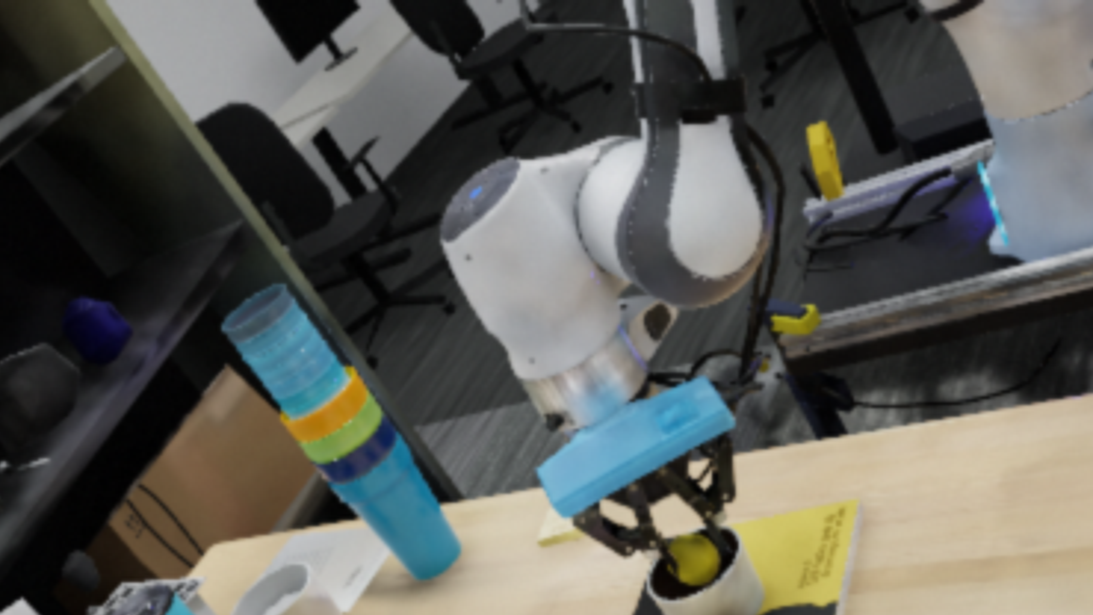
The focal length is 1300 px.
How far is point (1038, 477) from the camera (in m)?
1.00
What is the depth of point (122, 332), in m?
2.09
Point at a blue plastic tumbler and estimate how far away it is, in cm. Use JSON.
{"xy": [426, 554], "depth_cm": 134.4}
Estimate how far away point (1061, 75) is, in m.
1.04
